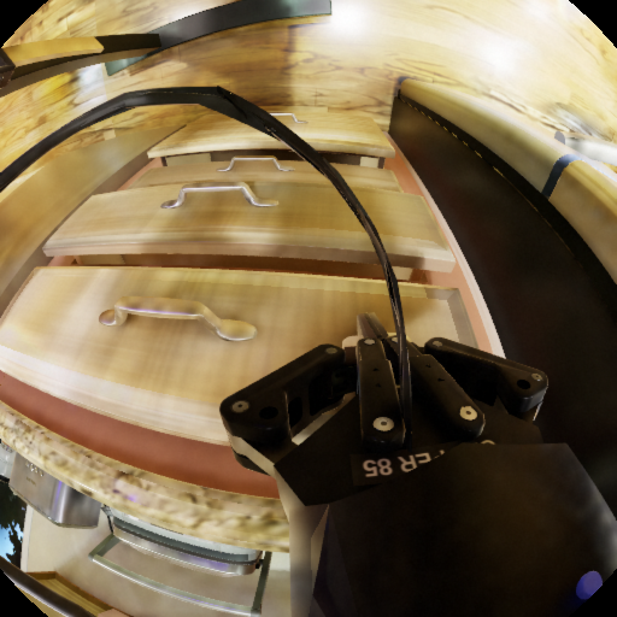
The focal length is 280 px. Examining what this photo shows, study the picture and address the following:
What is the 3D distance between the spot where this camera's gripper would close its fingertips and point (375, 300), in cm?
3.4

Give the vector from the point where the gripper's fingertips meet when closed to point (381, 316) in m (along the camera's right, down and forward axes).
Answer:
(0.014, -0.006, 0.017)

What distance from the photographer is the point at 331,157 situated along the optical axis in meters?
0.66

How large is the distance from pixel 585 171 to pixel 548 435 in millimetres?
204

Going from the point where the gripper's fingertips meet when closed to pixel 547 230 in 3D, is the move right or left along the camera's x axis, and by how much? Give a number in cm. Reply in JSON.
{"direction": "right", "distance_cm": 16.3}

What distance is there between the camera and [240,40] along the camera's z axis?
0.49 meters

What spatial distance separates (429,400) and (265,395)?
5.3 centimetres

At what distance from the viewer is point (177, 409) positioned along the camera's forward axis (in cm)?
13.6

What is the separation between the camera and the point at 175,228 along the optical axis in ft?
0.74

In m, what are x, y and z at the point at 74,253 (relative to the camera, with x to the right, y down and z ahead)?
(-0.265, -0.062, 0.232)

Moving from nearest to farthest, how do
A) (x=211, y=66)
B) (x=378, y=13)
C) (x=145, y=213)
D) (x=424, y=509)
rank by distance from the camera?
1. (x=424, y=509)
2. (x=145, y=213)
3. (x=378, y=13)
4. (x=211, y=66)

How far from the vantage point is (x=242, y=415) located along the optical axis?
7.9cm

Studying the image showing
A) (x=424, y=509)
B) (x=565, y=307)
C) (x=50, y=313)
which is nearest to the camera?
(x=424, y=509)

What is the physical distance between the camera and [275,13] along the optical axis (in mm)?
393

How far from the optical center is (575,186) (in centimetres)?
12.6

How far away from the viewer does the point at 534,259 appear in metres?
0.18

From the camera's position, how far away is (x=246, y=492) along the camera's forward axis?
14.5 centimetres

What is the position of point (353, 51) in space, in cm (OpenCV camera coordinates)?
(12.1, -68.9, 51.2)

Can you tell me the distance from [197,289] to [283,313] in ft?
0.23

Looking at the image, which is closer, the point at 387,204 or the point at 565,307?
the point at 565,307

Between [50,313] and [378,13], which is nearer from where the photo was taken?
[50,313]

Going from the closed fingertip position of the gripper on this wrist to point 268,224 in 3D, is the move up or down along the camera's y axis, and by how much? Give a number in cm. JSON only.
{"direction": "up", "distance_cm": 8.4}

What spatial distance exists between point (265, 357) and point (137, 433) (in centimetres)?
11.6

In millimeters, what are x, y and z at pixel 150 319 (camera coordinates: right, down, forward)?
(-112, 8, 174)

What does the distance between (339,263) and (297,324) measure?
8.24 inches

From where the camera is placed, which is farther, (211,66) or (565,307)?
(211,66)

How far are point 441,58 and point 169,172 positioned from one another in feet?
2.52
